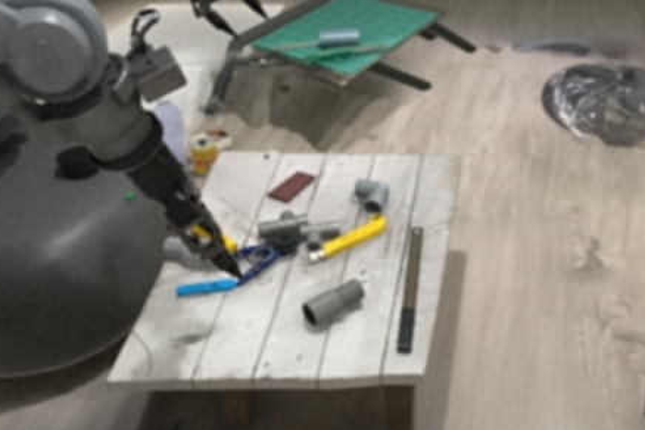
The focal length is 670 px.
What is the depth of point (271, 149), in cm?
165.5
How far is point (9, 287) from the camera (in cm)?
92.7
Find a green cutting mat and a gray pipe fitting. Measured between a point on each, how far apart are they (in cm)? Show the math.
Green cutting mat: at (388, 27), depth ≈ 165.3 cm
Gray pipe fitting: at (335, 305), depth ≈ 83.1 cm
Gap across the image ≈ 66.5 cm
Depth gap = 165.3 − 83.1 = 82.2 cm
Total distance = √(gap across the image² + depth gap²) = √(66.5² + 82.2²) = 105.7 cm
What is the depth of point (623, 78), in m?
1.713
